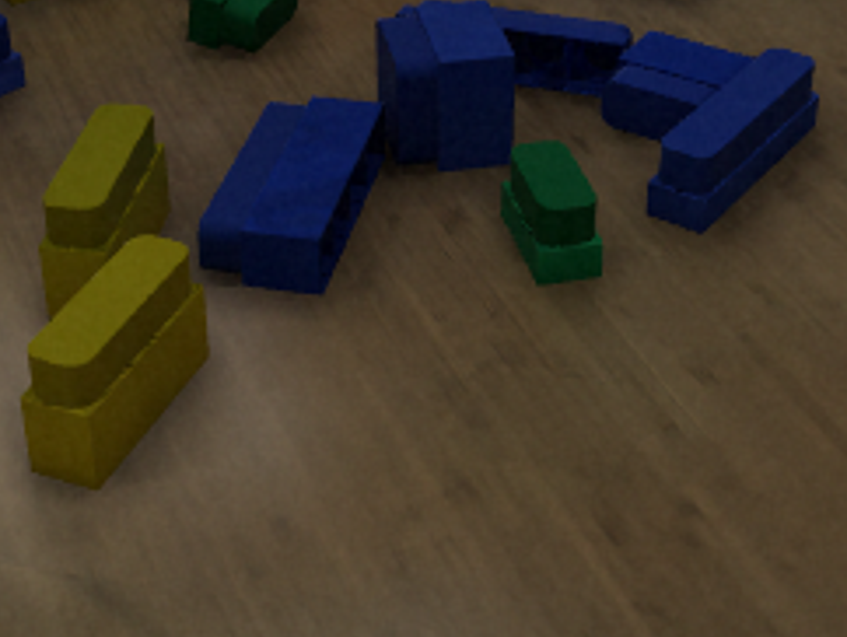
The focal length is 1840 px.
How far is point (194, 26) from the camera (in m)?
1.029
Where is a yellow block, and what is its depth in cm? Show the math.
Position in the image: (103, 344)
Edge pixels: (28, 460), (188, 267)
Apparent span = √((188 - 28)² + (460 - 267)²) = 251 px
Actual span ≈ 10.1 cm
Distance = focal length × actual span / apparent span = 1840 × 10.1 / 251 = 74.0 cm
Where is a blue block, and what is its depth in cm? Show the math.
Position in the image: (435, 50)
Edge pixels: (441, 4), (453, 170)
Apparent span = √((453 - 441)² + (170 - 4)²) = 166 px
Actual span ≈ 8.6 cm
Distance = focal length × actual span / apparent span = 1840 × 8.6 / 166 = 95.3 cm
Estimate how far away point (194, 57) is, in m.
1.027
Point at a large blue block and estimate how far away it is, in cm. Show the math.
Position in the image: (278, 194)
Edge pixels: (234, 159), (359, 215)
Apparent span = √((359 - 234)² + (215 - 159)²) = 137 px
Actual span ≈ 6.7 cm
Distance = focal length × actual span / apparent span = 1840 × 6.7 / 137 = 90.0 cm
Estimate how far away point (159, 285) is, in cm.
74.0
